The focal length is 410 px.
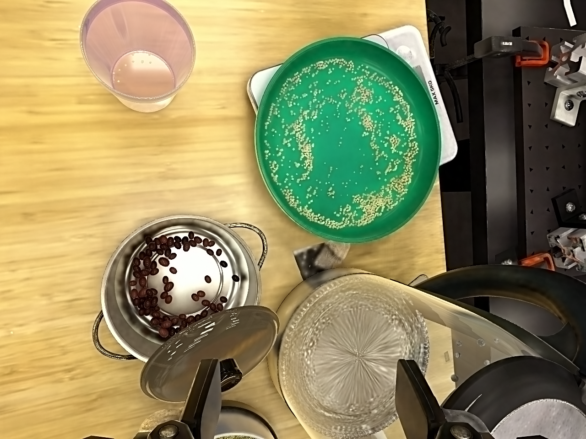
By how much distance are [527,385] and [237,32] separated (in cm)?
35.6

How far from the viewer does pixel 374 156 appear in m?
0.40

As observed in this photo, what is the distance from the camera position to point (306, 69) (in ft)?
1.22

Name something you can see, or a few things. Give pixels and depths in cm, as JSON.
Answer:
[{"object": "pink cup", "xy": [160, 61], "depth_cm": 35.7}, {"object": "green plate", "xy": [384, 62], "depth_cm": 38.8}, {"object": "dark lid", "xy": [250, 326], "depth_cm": 31.5}]

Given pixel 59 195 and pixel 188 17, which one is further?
pixel 188 17

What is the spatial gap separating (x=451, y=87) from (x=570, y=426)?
1.359ft

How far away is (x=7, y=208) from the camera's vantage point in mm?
327

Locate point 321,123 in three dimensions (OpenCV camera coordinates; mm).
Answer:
(26, -90, 380)

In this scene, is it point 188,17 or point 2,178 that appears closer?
point 2,178

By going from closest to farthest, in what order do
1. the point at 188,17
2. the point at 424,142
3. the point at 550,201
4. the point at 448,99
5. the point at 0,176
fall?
the point at 0,176 → the point at 188,17 → the point at 424,142 → the point at 550,201 → the point at 448,99

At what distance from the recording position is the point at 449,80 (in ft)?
1.67

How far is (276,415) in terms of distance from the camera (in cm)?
40.2

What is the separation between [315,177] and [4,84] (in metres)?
0.27

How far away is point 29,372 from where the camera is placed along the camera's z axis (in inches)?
13.18

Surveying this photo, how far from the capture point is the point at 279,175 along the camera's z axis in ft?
1.21

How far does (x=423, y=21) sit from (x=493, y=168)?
186 mm

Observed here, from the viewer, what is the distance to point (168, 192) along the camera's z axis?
0.36m

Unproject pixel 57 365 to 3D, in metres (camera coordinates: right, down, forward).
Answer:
(-0.198, 0.123, 0.341)
